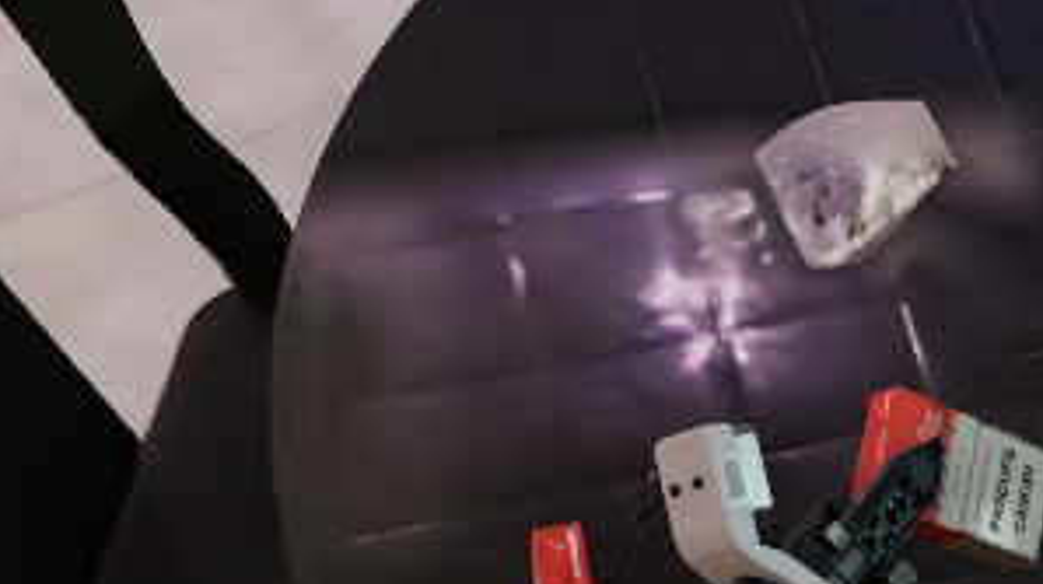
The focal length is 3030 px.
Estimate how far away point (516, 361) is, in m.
1.578
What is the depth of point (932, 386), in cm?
157.0
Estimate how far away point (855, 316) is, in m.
1.598
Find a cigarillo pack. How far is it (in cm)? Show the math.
Pixel: (992, 505)
Edge pixels: (928, 538), (979, 419)
Size in the image = sqrt((979 - 928)^2 + (538 - 419)^2) = 129 px
Physical size: about 5.9 cm
Depth = focal length * physical size / size in the image = 3030 * 5.9 / 129 = 138.6 cm
